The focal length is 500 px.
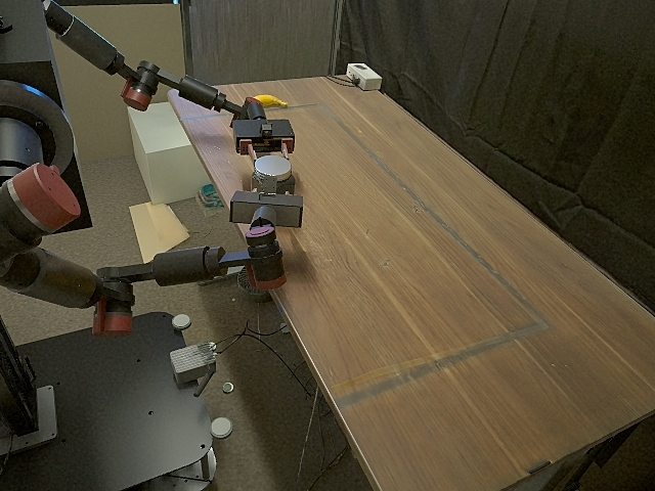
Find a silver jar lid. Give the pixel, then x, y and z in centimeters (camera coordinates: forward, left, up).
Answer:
(263,169), at (109.9, 14.0, 16.7)

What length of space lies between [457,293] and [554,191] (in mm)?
421

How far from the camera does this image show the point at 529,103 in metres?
1.27

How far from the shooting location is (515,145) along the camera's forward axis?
4.380 feet

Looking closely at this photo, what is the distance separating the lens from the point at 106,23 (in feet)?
8.03

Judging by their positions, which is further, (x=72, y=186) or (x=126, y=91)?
(x=126, y=91)

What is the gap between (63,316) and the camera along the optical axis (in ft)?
6.51

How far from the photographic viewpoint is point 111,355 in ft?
4.97

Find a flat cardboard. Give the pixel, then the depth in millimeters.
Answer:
(158, 218), 2493 millimeters

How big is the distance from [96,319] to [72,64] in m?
2.14

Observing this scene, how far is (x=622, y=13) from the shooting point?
40.47 inches

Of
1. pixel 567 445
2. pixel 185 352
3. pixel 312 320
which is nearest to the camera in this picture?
pixel 567 445

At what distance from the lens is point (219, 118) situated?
153.8 centimetres

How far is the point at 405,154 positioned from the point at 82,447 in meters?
1.19

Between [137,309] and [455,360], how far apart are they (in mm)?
1520

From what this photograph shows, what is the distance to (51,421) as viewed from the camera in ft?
4.34

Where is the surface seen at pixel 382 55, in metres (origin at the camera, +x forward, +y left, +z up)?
(1.793, -0.196, 0.680)

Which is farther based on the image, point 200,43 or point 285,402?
point 200,43

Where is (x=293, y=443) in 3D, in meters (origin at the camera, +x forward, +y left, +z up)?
(1.682, 0.115, -0.665)
